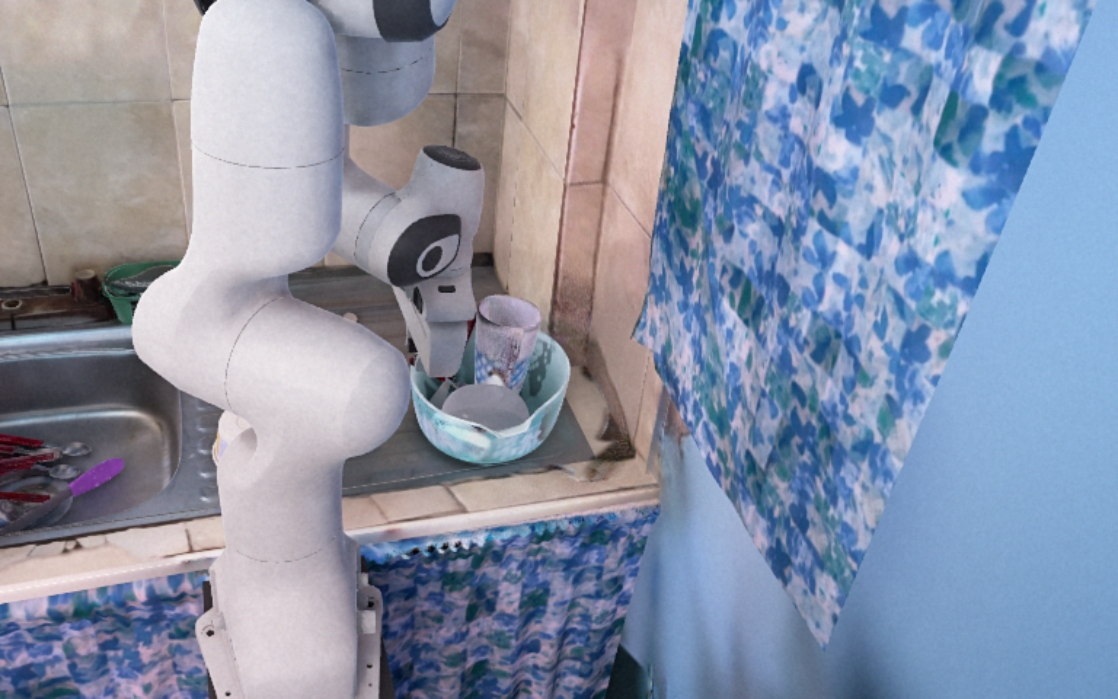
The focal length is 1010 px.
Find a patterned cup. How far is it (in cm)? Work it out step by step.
Position in the image: (516, 331)
Endpoints: (494, 384), (513, 295)
Size in pixels = √((513 − 494)² + (384 − 295)²) = 91 px
Actual size ≈ 12.3 cm
Depth = focal length × actual size ÷ size in pixels = 1010 × 12.3 ÷ 91 = 136.5 cm
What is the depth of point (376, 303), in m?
1.555
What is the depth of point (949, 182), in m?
0.639
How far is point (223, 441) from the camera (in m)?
1.231
